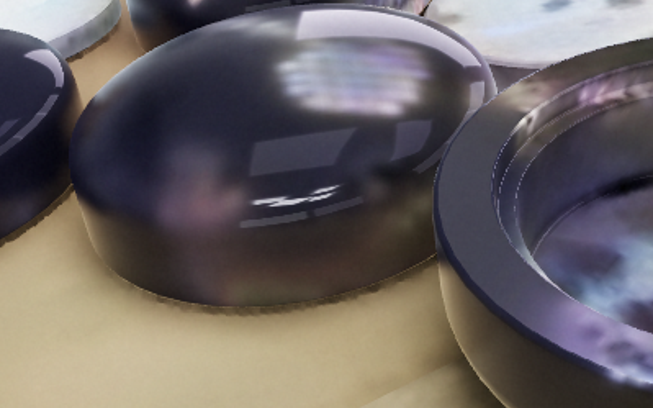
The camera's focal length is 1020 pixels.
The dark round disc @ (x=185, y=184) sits 0.128 m from the camera.
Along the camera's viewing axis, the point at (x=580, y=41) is 0.170 m out.
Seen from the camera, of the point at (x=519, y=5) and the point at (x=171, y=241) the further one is the point at (x=519, y=5).
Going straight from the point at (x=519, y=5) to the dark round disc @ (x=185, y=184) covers 0.084 m.
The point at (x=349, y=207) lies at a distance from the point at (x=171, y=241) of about 0.023 m.
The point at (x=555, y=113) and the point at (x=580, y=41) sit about 0.053 m from each other.
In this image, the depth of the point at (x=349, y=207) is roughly 0.125 m.
